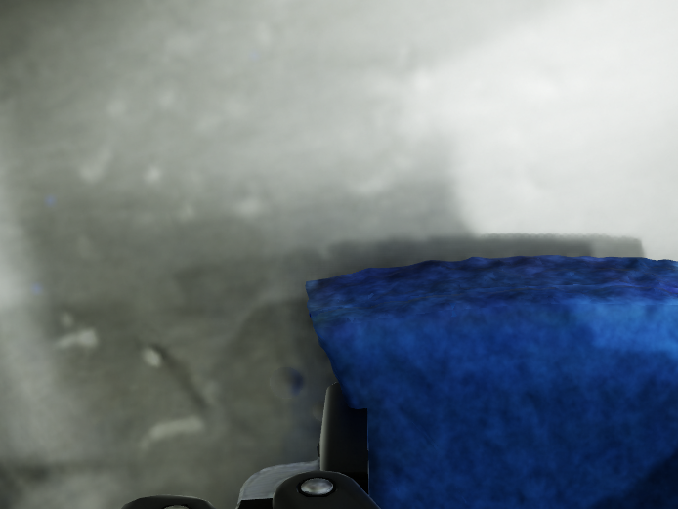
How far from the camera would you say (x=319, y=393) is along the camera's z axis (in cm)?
18.6

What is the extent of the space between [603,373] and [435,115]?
0.059m

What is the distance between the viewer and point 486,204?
0.177 m

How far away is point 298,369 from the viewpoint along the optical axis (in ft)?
0.607

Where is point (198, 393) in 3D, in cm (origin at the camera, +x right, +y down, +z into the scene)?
(-2.9, 2.9, 18.6)

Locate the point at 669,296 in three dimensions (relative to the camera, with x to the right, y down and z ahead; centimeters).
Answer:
(5.4, 0.7, 14.7)

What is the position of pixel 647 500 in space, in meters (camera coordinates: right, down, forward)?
(0.052, 0.041, 0.151)

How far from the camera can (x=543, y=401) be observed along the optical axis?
5.84 inches

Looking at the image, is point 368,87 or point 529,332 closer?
point 529,332

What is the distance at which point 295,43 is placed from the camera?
171mm

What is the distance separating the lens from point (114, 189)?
0.178 metres

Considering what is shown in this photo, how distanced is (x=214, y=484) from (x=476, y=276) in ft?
0.247

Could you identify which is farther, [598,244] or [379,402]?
[598,244]

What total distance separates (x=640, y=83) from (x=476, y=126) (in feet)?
0.105

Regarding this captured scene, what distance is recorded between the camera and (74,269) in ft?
0.594

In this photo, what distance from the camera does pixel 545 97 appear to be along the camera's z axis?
0.171 m

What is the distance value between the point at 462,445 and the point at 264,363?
0.051m

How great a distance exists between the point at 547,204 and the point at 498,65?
0.029 meters

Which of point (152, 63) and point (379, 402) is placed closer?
point (379, 402)

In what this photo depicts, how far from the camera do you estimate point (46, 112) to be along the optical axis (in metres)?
0.175

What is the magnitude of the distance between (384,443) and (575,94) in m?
0.076
